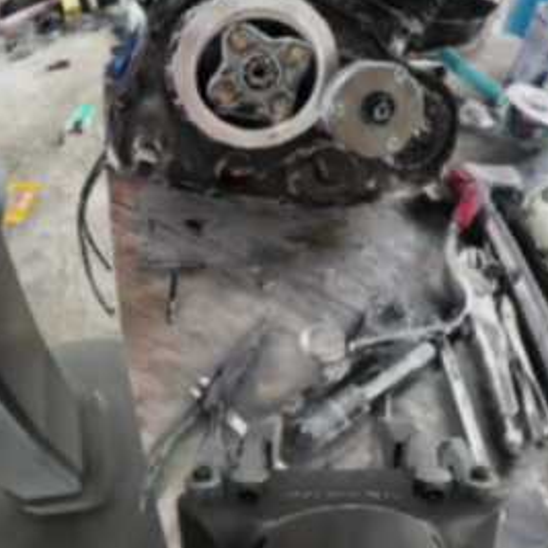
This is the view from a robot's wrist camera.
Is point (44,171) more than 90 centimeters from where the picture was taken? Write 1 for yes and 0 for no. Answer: 1
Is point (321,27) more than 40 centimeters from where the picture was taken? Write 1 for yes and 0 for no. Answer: 0
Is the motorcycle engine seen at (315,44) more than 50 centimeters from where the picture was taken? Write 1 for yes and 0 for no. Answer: 0
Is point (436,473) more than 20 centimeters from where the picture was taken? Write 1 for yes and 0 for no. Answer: 0
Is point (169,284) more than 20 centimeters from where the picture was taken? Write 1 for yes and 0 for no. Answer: 1
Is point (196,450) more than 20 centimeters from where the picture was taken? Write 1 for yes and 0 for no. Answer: 1
